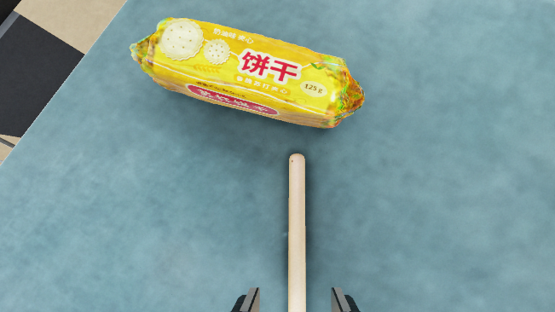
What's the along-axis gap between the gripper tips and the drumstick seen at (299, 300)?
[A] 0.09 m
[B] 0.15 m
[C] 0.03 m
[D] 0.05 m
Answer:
[C] 0.03 m
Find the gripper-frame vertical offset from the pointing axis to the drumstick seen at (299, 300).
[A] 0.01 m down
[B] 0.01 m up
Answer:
[A] 0.01 m down
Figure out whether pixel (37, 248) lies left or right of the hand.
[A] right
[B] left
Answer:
[B] left
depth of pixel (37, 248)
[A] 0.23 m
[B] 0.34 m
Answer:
[A] 0.23 m
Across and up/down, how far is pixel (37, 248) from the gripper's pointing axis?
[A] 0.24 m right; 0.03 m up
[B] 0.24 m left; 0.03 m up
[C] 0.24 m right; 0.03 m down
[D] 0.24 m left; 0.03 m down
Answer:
[B] 0.24 m left; 0.03 m up
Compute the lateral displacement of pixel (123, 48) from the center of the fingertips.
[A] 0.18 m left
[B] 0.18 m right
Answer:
[A] 0.18 m left
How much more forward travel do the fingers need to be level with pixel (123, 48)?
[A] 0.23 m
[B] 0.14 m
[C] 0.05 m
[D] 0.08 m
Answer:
[C] 0.05 m
